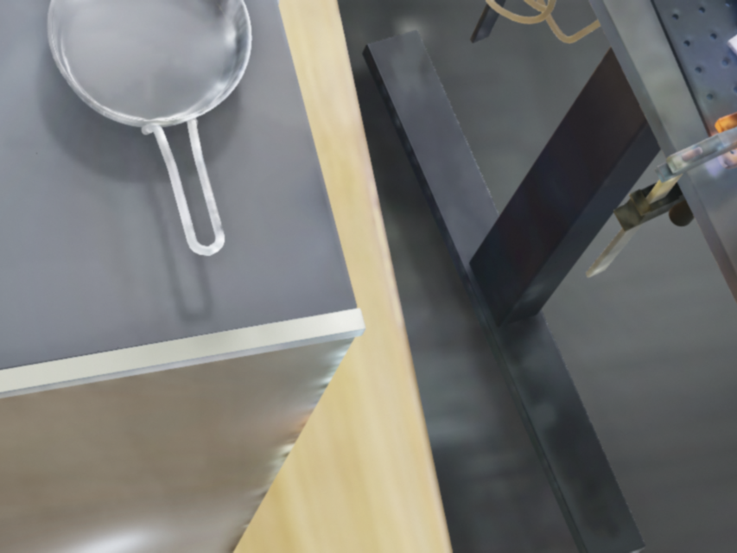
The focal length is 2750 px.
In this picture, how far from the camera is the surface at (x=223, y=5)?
5.5 feet from the camera.
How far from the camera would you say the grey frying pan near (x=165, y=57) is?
I'd estimate 5.4 feet.
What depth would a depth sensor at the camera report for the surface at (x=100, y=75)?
It's about 5.4 feet away.
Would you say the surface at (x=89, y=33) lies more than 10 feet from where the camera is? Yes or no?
no
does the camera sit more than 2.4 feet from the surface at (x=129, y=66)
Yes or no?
yes
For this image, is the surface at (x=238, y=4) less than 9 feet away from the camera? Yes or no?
yes
